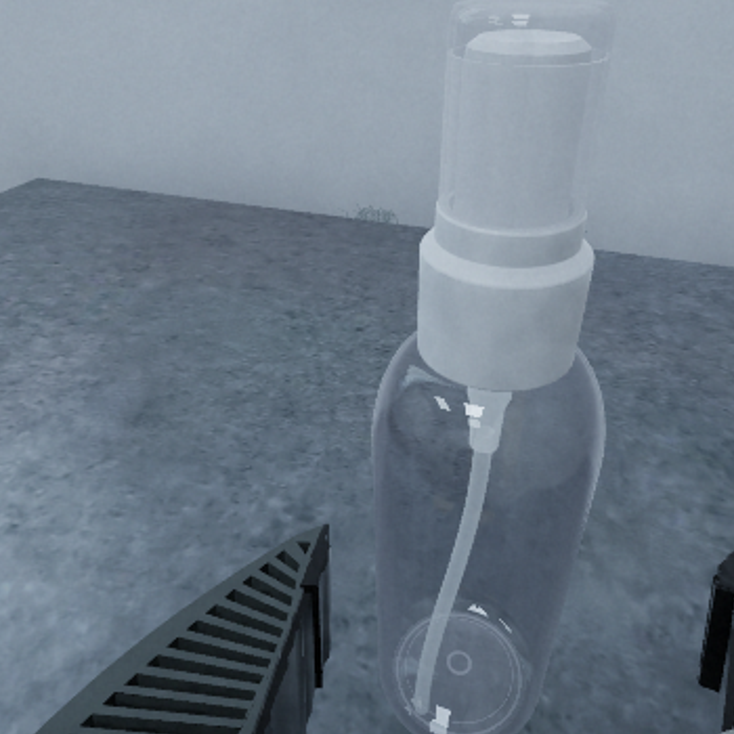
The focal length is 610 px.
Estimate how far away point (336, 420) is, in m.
0.22
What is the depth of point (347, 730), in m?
0.13
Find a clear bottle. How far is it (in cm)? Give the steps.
Position in the image: (462, 632)
Opposite edges: (375, 536), (576, 556)
Size in pixels = sqrt((576 - 375)^2 + (556 - 536)^2) = 202 px
Actual size: about 3.3 cm
Depth = focal length * actual size / size in pixels = 610 * 3.3 / 202 = 10.0 cm
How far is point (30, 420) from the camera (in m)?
0.22
